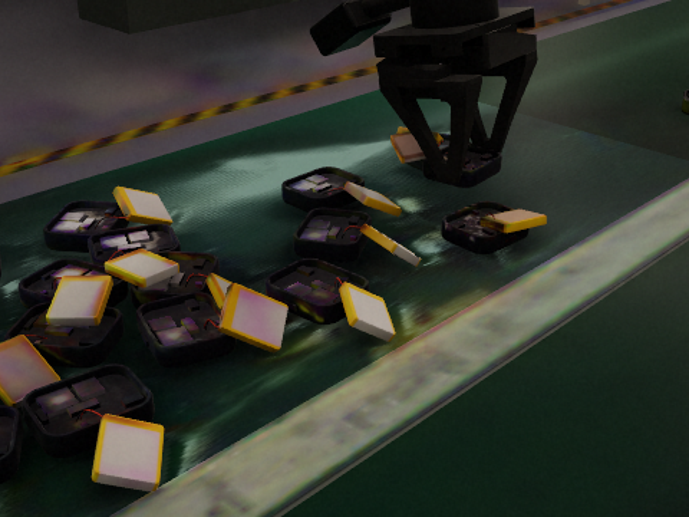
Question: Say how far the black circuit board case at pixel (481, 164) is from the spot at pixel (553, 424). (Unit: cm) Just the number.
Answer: 25.5

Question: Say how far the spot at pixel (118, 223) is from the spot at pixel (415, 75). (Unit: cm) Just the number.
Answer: 20.6

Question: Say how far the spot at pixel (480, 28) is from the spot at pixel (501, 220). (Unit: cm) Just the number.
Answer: 11.8

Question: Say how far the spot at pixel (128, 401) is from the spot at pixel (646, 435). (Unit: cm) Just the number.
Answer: 23.4

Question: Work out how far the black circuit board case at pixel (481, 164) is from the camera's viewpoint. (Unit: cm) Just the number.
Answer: 64.3

